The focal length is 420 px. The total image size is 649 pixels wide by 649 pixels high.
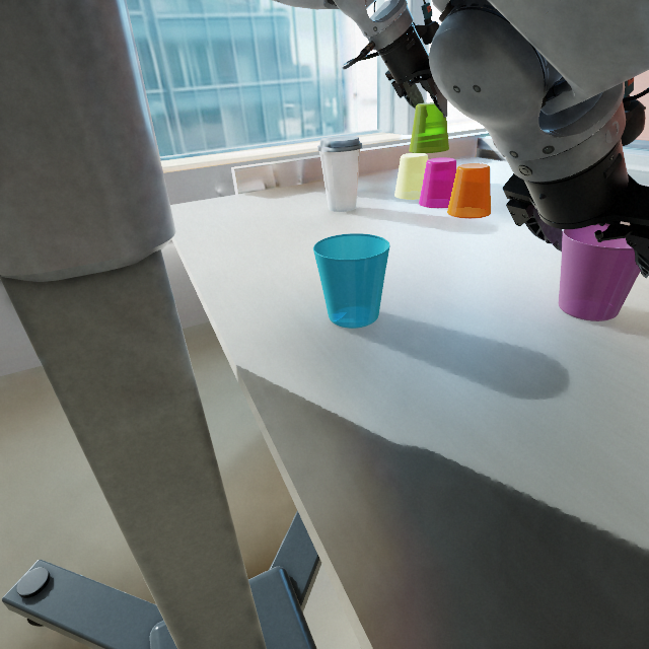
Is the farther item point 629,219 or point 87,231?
point 629,219

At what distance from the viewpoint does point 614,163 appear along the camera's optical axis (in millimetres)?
300

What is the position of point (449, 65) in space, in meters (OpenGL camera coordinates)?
(0.073, 0.151, -0.246)

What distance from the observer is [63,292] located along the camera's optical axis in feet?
0.93

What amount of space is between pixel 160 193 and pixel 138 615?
2.764 feet

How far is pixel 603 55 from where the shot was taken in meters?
0.17

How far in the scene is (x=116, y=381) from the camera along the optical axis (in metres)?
0.33

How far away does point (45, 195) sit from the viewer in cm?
24.0

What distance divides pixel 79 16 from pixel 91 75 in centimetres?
2.6

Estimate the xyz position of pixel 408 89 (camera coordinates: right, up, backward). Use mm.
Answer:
(157, 440, -794)

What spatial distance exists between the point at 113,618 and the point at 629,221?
3.281 ft

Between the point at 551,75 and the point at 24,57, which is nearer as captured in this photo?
the point at 24,57

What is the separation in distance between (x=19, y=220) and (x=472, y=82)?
0.890ft

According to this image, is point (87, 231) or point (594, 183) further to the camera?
point (594, 183)

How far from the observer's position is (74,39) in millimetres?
215

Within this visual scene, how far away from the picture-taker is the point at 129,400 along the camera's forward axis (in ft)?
1.10

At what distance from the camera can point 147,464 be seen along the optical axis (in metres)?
0.37
